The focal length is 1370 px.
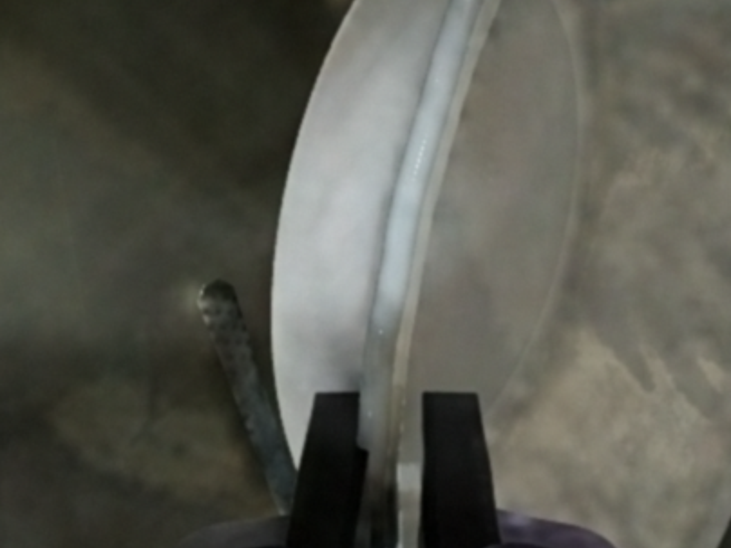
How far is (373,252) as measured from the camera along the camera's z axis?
162 mm

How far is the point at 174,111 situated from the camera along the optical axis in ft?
1.40

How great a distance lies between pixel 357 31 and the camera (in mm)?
185

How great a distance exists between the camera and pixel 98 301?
1.425ft

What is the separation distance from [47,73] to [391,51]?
253 millimetres

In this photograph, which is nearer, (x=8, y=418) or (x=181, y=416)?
(x=8, y=418)

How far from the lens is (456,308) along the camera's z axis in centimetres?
24.5

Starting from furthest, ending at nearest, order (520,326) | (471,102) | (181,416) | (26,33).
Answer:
(181,416)
(26,33)
(520,326)
(471,102)

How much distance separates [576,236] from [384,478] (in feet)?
0.47

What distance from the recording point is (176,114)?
42.6 cm

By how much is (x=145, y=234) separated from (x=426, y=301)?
0.22m

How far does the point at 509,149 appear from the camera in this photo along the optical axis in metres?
0.25

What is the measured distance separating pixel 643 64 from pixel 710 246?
4.3cm

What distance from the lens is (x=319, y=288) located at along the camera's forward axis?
17.4 cm

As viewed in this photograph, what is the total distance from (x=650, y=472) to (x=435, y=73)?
159 mm

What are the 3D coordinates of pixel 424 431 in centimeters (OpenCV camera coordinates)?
(0.7, 1.8, 15.3)

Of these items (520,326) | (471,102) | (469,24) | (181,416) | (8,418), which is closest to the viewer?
(469,24)

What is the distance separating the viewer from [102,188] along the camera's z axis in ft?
1.39

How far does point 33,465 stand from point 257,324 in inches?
3.42

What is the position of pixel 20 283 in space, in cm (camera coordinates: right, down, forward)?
(-10.5, 0.3, 41.9)

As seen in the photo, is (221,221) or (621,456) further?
(221,221)

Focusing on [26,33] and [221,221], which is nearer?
[26,33]

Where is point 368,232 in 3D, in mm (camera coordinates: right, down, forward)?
(0, -5, 164)
